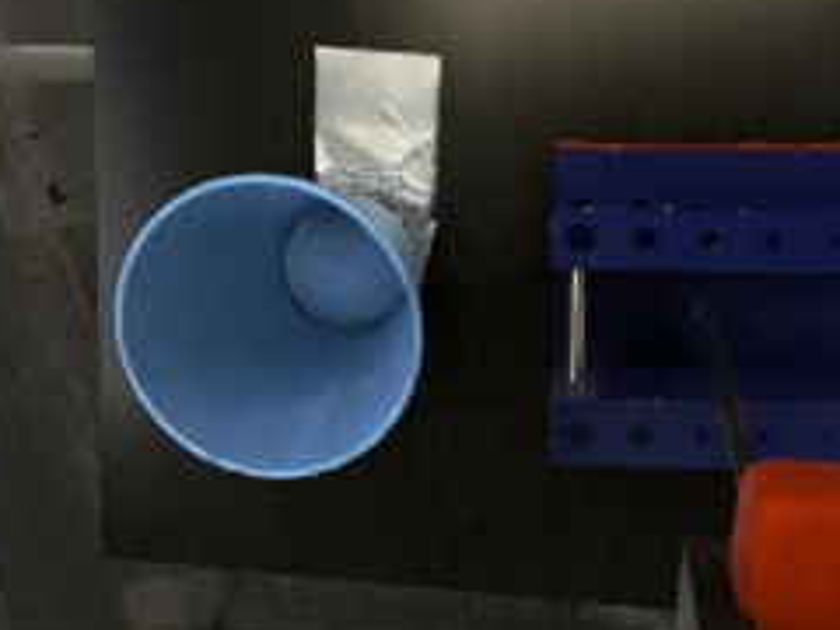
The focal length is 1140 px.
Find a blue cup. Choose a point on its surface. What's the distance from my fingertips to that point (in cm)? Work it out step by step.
Where the fingertips would meet: pixel (774, 618), depth ≈ 15.9 cm
Blue cup: pixel (232, 285), depth ≈ 41.2 cm
Forward = object depth − fingertip depth = 41.2 − 15.9 = 25.3 cm
Right of the fingertips ≈ -15.1 cm
Down from the fingertips ≈ -7.7 cm
Total distance = √(forward² + right² + down²) = √(25.3² + (-15.1)² + (-7.7)²) = 30.5 cm
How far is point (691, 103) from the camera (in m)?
0.443
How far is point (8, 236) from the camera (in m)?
1.420
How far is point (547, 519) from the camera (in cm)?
49.2
